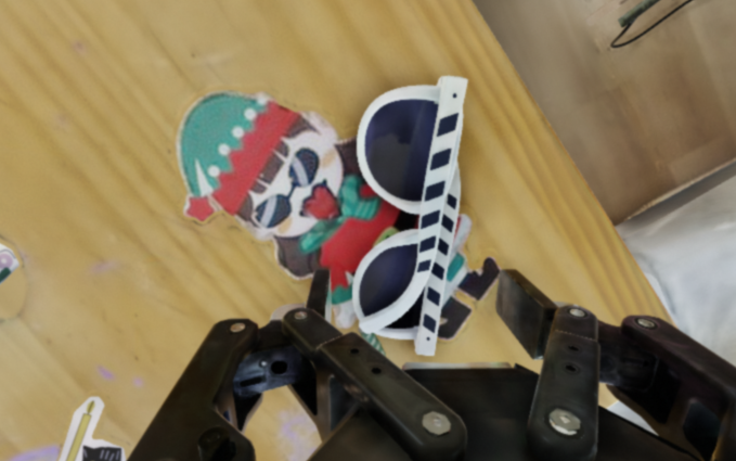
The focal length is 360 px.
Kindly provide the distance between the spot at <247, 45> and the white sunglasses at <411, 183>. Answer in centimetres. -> 9.6 cm.
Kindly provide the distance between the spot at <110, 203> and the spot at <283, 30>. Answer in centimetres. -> 11.3 cm.
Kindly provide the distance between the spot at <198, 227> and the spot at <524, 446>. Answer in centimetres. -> 15.6 cm.
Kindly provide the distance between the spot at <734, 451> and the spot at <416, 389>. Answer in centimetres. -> 6.4 cm.
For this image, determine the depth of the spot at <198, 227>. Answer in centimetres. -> 16.9 cm.
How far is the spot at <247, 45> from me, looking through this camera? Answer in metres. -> 0.161 m.
